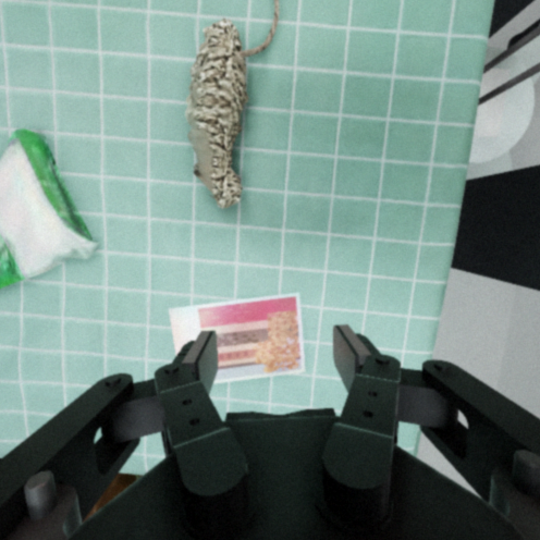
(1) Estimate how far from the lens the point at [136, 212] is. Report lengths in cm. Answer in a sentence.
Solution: The z-distance from the camera to the point at [136, 212] is 30.8 cm.
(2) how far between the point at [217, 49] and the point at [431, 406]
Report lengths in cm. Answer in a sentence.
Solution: A string stretched from the point at [217, 49] to the point at [431, 406] would measure 28.0 cm.
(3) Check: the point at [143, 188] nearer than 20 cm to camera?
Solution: No.
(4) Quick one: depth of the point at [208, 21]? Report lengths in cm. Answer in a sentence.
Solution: Relative to the camera, the point at [208, 21] sits at a depth of 27.9 cm.
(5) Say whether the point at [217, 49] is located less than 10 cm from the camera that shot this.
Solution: No.
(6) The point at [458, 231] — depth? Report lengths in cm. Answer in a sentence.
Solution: In camera coordinates, the point at [458, 231] has a depth of 47.4 cm.
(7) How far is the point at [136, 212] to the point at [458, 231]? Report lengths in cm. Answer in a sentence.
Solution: The direct distance between the point at [136, 212] and the point at [458, 231] works out to 47.0 cm.
